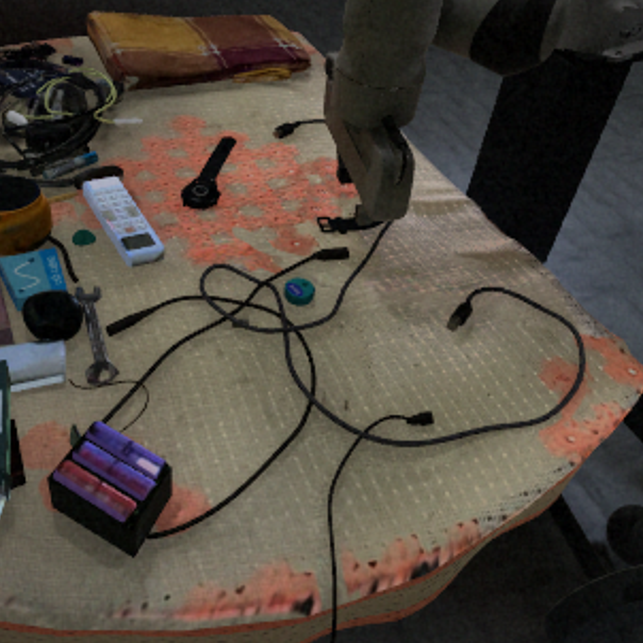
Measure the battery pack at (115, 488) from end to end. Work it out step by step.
Real size ≈ 8.4 cm
Edges: (64, 457), (159, 514)
Apparent size = √((159 - 64)² + (514 - 457)²) = 111 px
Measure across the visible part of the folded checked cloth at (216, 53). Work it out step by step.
Real size ≈ 33.4 cm
Edges: (96, 50), (310, 56)
Apparent size = √((310 - 96)² + (56 - 50)²) = 214 px
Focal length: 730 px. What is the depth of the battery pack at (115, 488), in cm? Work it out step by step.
Depth = focal length · real size / apparent size = 730 · 8.4 / 111 = 55.2 cm
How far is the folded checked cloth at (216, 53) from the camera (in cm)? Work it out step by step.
Depth = focal length · real size / apparent size = 730 · 33.4 / 214 = 113.9 cm
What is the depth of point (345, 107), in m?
0.721
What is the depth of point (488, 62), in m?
0.695
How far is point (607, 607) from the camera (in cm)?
83.8
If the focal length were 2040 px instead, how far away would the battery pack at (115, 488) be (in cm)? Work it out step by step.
Depth = focal length · real size / apparent size = 2040 · 8.4 / 111 = 154.4 cm
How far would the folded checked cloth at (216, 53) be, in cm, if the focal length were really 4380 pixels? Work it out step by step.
Depth = focal length · real size / apparent size = 4380 · 33.4 / 214 = 683.6 cm
